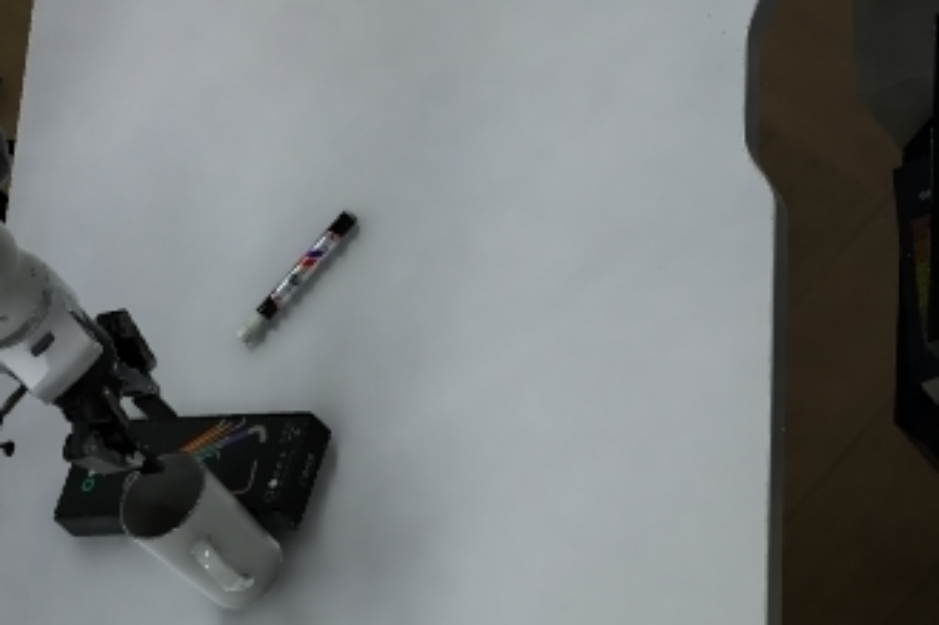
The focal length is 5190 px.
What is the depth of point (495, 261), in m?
4.341
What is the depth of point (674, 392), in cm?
414.9
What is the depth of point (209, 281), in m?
4.518
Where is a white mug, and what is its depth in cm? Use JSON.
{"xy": [195, 535], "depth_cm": 419.5}
